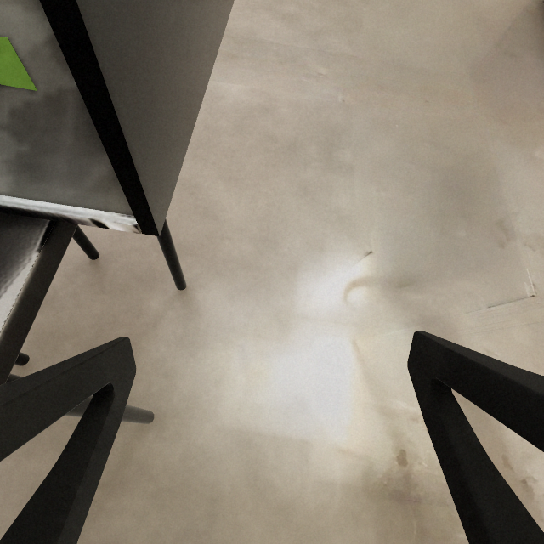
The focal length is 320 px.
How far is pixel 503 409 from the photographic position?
0.063 meters

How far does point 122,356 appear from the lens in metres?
0.098

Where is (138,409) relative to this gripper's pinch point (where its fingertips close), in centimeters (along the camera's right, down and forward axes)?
(-29.1, 27.5, 60.6)

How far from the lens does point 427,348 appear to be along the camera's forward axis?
92mm

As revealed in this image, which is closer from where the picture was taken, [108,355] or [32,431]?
[32,431]

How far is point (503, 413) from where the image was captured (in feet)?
0.208

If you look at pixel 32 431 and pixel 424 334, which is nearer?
pixel 32 431

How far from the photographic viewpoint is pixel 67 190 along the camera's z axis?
21.0cm

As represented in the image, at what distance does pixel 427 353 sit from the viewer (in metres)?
0.092

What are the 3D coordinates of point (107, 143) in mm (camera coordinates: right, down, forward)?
(-82, -65, 163)

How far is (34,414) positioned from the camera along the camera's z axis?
6.3 centimetres

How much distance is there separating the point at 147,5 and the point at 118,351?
0.170 metres

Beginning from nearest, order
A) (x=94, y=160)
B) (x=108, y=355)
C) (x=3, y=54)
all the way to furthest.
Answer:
(x=108, y=355) < (x=3, y=54) < (x=94, y=160)

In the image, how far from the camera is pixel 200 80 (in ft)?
0.941

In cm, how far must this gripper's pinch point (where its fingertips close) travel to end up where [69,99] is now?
14.6

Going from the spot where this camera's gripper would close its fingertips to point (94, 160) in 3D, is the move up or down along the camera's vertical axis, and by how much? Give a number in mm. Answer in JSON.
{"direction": "up", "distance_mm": 88}

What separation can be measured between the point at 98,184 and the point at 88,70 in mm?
82

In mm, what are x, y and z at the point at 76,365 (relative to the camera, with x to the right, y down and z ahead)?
(-46, 22, 76)

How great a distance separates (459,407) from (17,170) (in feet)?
0.827

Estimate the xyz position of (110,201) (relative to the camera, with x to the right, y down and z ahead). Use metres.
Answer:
(-0.107, -0.047, 0.215)

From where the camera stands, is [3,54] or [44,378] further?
[3,54]

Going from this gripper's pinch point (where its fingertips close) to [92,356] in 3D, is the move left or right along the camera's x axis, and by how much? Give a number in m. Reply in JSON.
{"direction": "left", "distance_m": 0.045}

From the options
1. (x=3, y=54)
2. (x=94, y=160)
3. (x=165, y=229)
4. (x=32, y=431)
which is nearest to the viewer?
(x=32, y=431)

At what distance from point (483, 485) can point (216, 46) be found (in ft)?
1.292

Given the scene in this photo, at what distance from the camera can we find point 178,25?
209 mm

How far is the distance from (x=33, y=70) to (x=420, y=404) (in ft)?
0.642
